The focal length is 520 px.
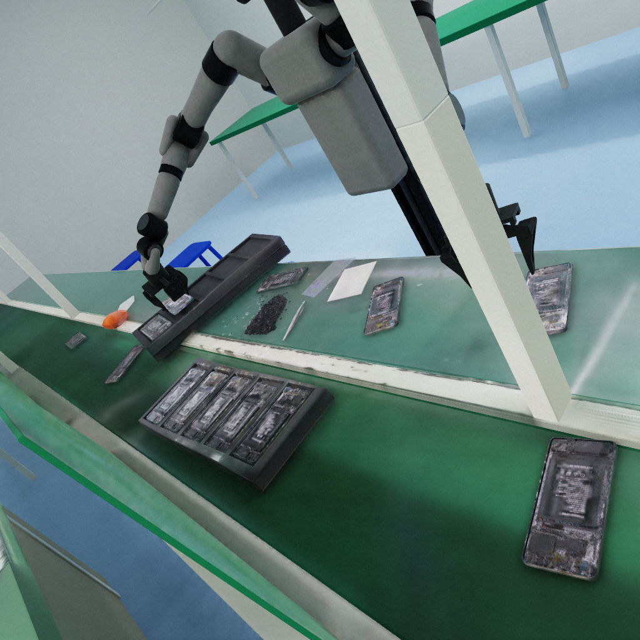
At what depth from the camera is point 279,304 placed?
133.5 centimetres

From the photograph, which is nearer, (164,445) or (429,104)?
(429,104)

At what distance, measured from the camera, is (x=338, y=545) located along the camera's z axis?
702 millimetres

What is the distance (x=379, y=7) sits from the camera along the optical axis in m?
0.410

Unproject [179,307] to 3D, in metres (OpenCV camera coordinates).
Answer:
(-0.408, -0.037, 1.503)

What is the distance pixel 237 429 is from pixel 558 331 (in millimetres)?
585

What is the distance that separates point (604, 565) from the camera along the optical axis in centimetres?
51.6

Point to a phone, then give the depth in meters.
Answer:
[195, 432], 1.057 meters

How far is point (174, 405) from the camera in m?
1.193

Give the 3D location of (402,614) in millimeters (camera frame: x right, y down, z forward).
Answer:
(93, 332, 585)

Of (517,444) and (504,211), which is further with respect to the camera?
(504,211)

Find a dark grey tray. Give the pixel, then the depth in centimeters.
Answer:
(240,257), 162.3 centimeters

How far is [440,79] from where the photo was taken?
1.516ft

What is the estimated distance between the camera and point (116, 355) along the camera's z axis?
1777 mm

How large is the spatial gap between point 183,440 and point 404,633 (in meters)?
0.622

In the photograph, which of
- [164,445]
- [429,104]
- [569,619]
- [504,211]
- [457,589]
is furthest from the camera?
[164,445]

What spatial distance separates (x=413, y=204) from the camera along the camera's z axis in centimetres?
143.2

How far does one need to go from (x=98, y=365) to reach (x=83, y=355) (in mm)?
228

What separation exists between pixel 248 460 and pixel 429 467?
32.6 cm
